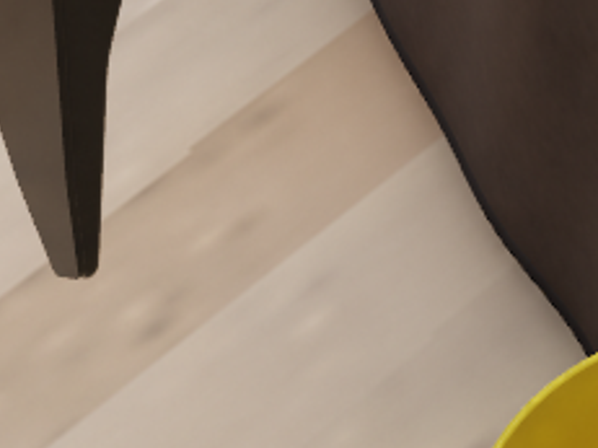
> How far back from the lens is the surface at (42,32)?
48.4 cm.
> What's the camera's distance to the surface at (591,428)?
75.9 cm.
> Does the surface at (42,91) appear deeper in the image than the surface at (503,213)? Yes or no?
No.
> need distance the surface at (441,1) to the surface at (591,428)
10.8 cm.
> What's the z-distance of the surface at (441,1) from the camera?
82.1 cm.
